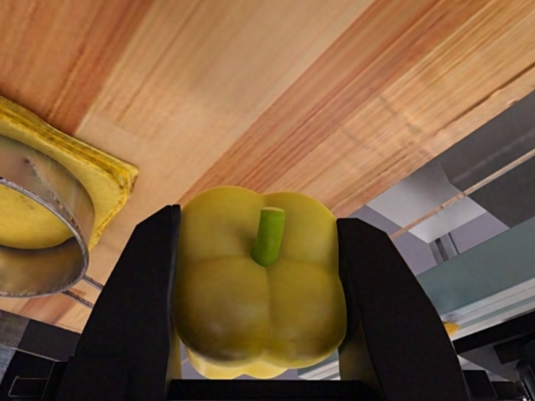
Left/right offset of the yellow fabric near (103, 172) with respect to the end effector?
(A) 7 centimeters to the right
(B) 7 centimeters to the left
B
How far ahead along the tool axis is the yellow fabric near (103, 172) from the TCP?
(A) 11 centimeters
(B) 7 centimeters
B
